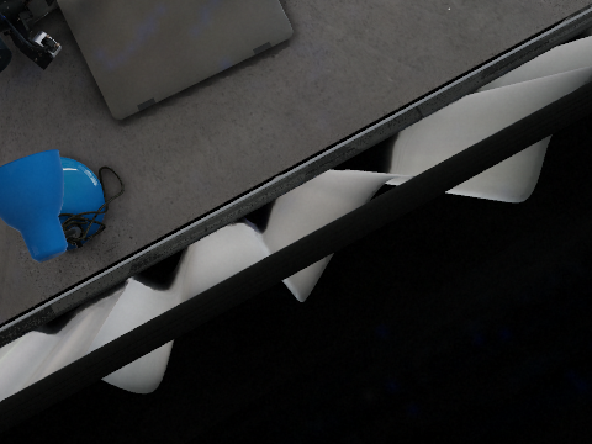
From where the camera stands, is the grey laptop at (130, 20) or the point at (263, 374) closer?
the grey laptop at (130, 20)
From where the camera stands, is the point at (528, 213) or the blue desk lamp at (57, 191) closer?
the blue desk lamp at (57, 191)
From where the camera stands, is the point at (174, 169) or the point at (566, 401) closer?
the point at (566, 401)
